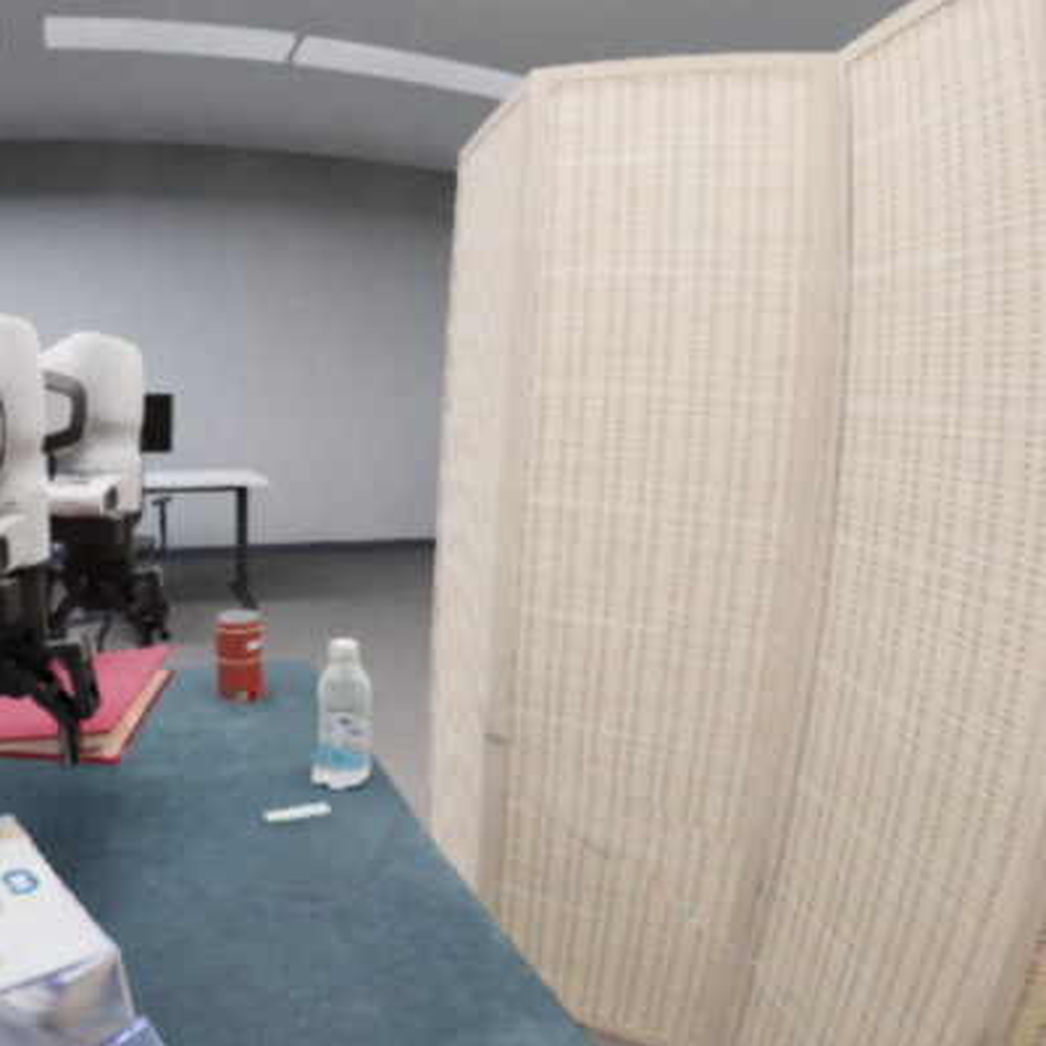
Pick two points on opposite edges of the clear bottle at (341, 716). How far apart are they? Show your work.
Physical size ≈ 13.8 cm
Edge pixels: (341, 662), (341, 788)
Size in pixels = 788 − 662 = 126 px
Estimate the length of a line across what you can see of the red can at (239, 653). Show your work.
Physical size ≈ 12.6 cm
Edge pixels: (239, 610), (239, 701)
Size in pixels = 701 − 610 = 91 px
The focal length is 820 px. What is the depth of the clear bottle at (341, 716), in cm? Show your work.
Depth = focal length × physical size ÷ size in pixels = 820 × 13.8 ÷ 126 = 89.8 cm
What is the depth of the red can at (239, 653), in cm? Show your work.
Depth = focal length × physical size ÷ size in pixels = 820 × 12.6 ÷ 91 = 113.5 cm
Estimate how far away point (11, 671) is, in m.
0.523
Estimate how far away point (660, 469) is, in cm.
119.3
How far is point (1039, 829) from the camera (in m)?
0.663
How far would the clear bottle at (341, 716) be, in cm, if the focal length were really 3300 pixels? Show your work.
Depth = focal length × physical size ÷ size in pixels = 3300 × 13.8 ÷ 126 = 361.4 cm
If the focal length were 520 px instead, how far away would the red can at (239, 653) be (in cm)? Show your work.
Depth = focal length × physical size ÷ size in pixels = 520 × 12.6 ÷ 91 = 72.0 cm
